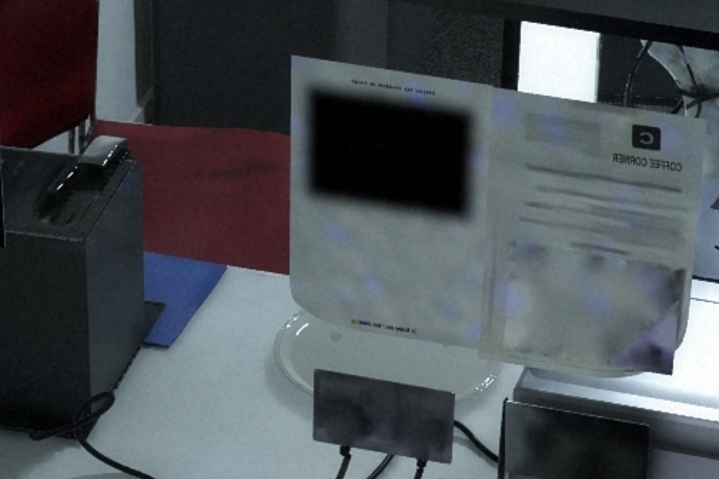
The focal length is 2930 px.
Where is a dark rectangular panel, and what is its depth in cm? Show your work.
Location: (539, 442)
Opposite edges: (505, 436), (647, 460)
Apparent size = sqrt((647 - 505)^2 + (460 - 436)^2) = 144 px
Physical size: about 14.5 cm
Distance = focal length * physical size / apparent size = 2930 * 14.5 / 144 = 295.0 cm
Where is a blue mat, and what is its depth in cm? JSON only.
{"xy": [176, 273], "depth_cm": 353.8}
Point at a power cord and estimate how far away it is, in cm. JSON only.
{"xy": [92, 401], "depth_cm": 313.5}
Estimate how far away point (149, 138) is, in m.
4.610
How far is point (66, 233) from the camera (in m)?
3.139
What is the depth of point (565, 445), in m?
2.904
